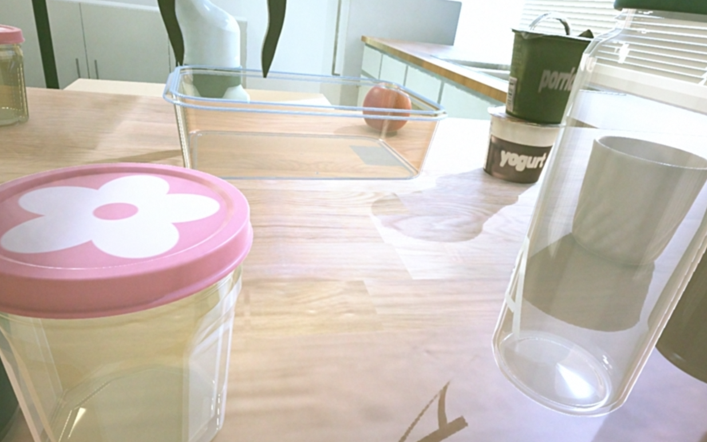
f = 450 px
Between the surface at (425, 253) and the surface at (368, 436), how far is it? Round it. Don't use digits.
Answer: seventeen centimetres
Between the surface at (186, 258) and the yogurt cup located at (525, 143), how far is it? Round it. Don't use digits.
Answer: forty-five centimetres
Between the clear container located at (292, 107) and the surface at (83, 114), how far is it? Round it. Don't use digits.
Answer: thirty-two centimetres
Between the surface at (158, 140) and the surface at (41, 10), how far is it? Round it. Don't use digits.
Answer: sixty-four centimetres
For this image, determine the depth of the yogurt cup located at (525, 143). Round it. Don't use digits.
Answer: forty-nine centimetres
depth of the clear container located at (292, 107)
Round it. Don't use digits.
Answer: forty centimetres
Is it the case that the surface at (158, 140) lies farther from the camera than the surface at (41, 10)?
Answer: nope
